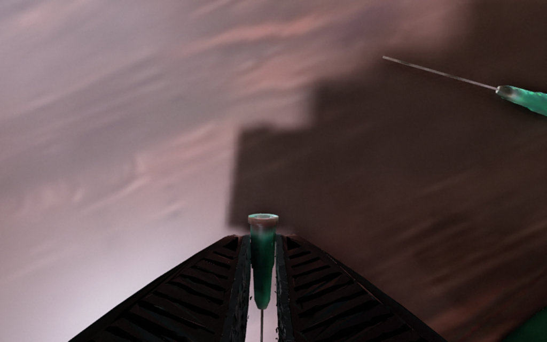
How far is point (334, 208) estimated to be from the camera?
0.417 feet

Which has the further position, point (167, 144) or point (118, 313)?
point (167, 144)

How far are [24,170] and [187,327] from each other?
9.0 centimetres

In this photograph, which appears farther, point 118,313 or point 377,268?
point 377,268

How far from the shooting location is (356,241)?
127mm

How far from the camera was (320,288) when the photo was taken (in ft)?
0.241

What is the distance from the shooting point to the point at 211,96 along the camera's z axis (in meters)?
0.126

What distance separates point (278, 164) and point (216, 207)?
22mm

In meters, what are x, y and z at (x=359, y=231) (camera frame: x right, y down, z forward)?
(0.025, 0.018, 0.127)

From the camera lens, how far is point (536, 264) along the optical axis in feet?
0.418

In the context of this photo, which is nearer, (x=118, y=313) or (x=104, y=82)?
(x=118, y=313)

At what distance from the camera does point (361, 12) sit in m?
0.124

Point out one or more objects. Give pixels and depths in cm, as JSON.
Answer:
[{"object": "green needle", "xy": [262, 280], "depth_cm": 9.5}]

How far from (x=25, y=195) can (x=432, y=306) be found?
125mm

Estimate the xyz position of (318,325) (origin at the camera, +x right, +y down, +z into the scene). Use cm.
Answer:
(0.7, 2.4, 6.6)

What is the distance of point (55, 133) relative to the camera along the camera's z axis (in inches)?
4.98

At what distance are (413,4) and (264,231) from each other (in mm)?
81

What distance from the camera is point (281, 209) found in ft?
0.417
